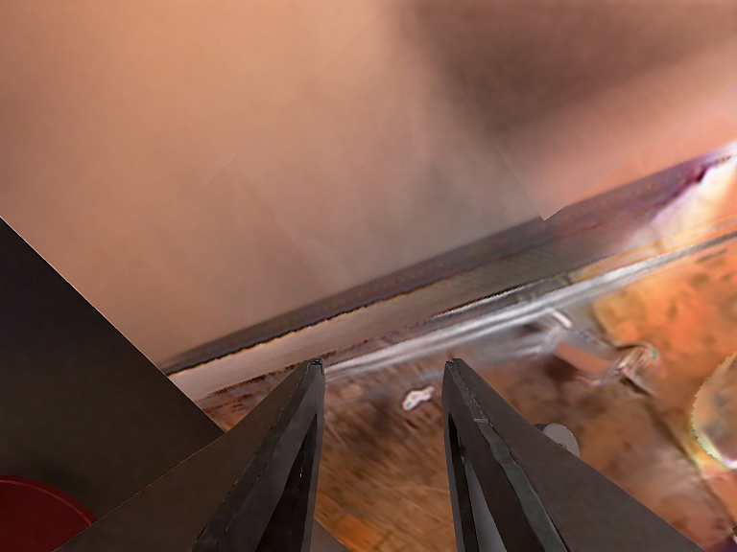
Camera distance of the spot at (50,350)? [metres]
Approx. 1.047 m
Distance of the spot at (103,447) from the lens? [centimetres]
Approx. 115.2 cm
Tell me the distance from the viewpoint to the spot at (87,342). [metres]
Approx. 1.034 m
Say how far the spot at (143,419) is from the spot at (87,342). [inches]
Approx. 11.4 in
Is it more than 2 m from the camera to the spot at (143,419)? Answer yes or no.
No
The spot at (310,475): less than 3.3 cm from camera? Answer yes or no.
No
